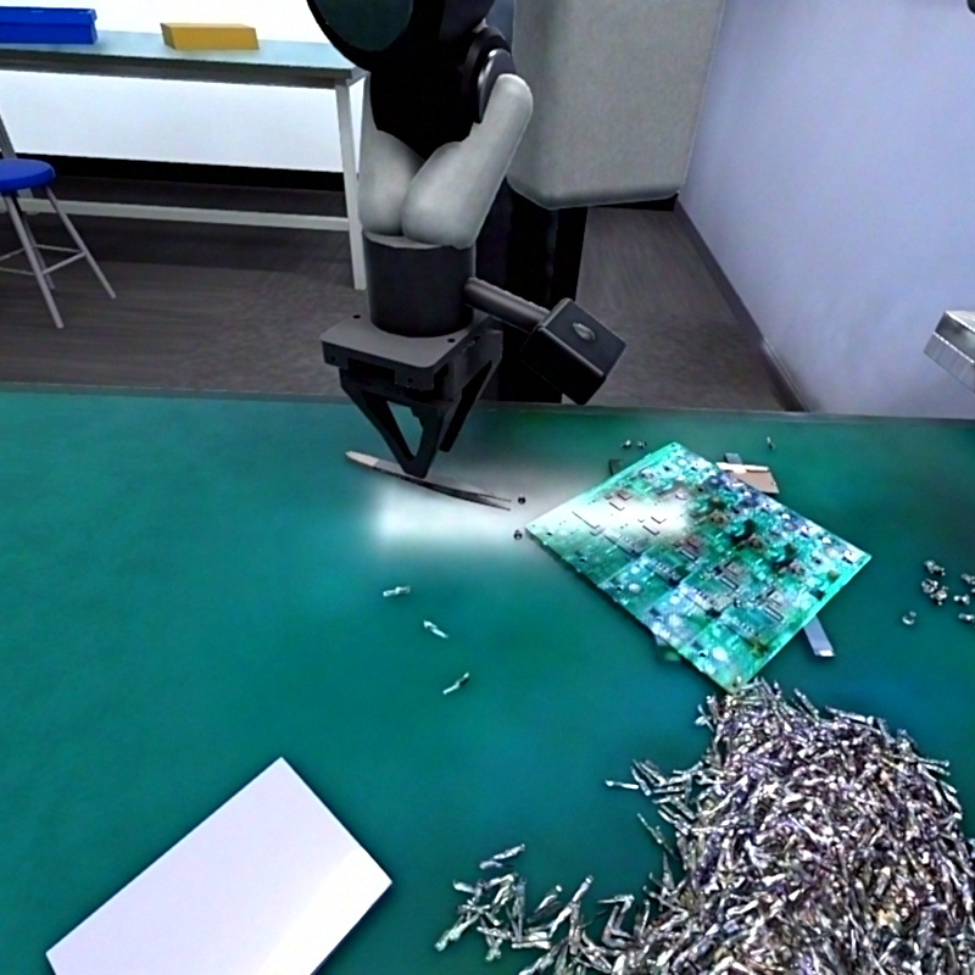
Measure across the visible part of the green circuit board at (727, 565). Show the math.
Physical size ≈ 14.6 cm
Opposite edges: (614, 474), (802, 626)
Size in pixels = √((802 − 614)² + (626 − 474)²) = 242 px
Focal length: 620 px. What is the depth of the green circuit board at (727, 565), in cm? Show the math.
Depth = focal length × physical size / size in pixels = 620 × 14.6 / 242 = 37.4 cm
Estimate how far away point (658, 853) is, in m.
0.25
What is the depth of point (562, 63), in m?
0.50
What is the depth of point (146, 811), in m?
0.25
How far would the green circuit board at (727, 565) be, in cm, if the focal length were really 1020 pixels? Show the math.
Depth = focal length × physical size / size in pixels = 1020 × 14.6 / 242 = 61.5 cm
